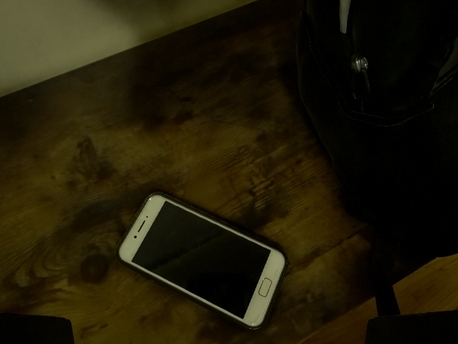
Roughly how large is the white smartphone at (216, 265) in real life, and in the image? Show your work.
True size ≈ 14.2 cm
Edges: (131, 222), (277, 296)
Size in the image = sqrt((277 - 131)^2 + (296 - 222)^2) = 164 px
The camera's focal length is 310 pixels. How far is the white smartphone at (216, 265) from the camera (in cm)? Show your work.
Distance = focal length * true size / size in the image = 310 * 14.2 / 164 = 26.8 cm
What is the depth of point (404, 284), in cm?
98.9
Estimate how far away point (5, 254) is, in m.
0.274
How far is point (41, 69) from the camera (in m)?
0.358
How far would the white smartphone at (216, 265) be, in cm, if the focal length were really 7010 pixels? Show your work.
Distance = focal length * true size / size in the image = 7010 * 14.2 / 164 = 607.0 cm
